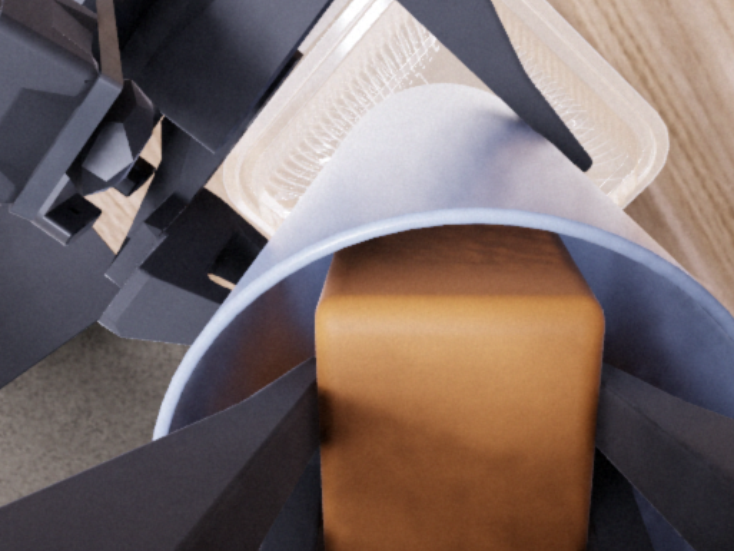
camera range to the spot at pixel (295, 229) (inches)	4.6
Euclidean distance the spot at pixel (276, 352) to the spot at pixel (711, 494) (inches)	4.6
sensor-to-spot at pixel (22, 271) distance (inches)	41.8
